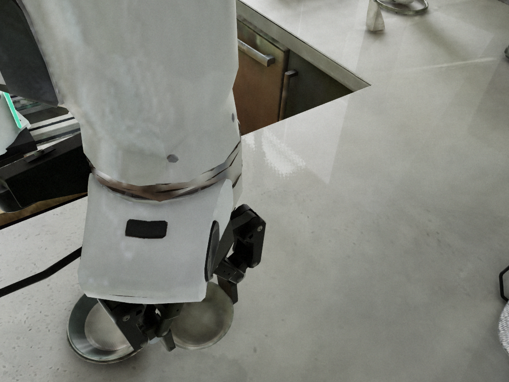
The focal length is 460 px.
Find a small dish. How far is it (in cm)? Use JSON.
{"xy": [76, 353], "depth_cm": 44.2}
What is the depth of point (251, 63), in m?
1.179
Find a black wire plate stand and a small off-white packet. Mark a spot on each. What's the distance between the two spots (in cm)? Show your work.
Black wire plate stand: at (501, 287), depth ≈ 54.5 cm
Small off-white packet: at (376, 22), depth ≈ 103.3 cm
Difference across the image ≈ 52.1 cm
Depth difference = 103.3 - 54.5 = 48.8 cm
Straight-line distance = √(difference across the image² + depth difference²) = √(52.1² + 48.8²) = 71.4 cm
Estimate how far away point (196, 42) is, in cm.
18.5
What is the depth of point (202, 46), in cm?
18.8
